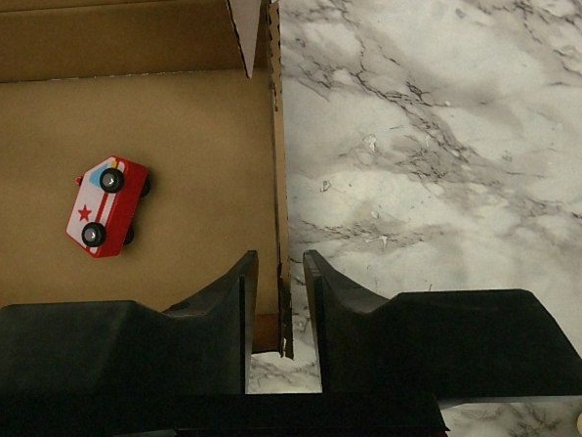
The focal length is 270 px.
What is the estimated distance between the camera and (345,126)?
0.639 ft

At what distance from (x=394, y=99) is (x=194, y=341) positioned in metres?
0.201

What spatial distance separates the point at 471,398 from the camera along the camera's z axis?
3.1 cm

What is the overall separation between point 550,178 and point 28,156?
383mm

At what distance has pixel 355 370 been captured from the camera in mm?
64

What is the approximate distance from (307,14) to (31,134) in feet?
0.729

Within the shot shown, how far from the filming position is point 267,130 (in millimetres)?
193

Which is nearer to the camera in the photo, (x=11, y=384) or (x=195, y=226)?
(x=11, y=384)

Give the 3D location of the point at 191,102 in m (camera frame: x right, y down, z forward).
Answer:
(-0.073, -0.085, 0.192)

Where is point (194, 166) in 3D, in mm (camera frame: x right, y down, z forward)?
(-71, -38, 194)

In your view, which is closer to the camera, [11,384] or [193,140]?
[11,384]

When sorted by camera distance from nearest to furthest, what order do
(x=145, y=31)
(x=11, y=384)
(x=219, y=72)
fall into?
(x=11, y=384) → (x=145, y=31) → (x=219, y=72)

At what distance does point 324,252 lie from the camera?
0.198m

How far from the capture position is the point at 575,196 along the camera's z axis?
19.7cm

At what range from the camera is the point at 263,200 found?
0.639 ft

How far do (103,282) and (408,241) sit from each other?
230mm

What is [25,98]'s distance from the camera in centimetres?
19.2
